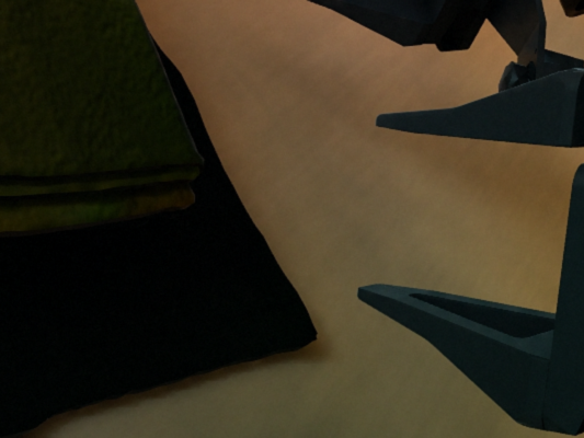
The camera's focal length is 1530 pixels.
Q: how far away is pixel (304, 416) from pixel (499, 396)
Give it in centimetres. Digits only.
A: 19.8
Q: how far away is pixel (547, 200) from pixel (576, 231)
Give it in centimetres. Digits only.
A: 53.4
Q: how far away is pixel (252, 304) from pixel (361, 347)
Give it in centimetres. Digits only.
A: 7.5
